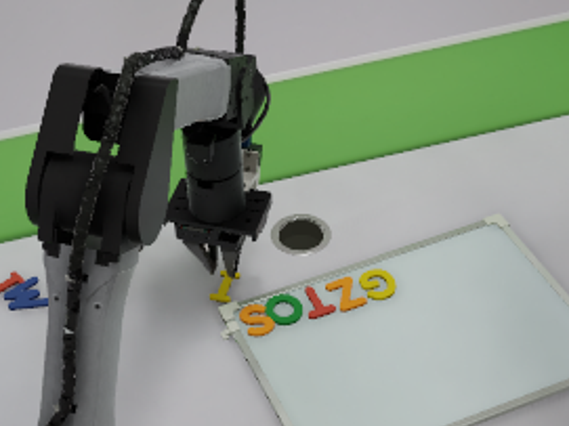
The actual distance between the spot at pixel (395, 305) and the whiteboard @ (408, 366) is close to 8 cm.
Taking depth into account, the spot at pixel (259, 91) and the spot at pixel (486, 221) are 33 cm apart.
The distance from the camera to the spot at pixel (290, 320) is 123 cm.
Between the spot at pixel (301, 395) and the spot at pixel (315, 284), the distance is 15 cm.
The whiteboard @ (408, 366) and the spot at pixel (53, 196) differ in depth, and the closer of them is the spot at pixel (53, 196).
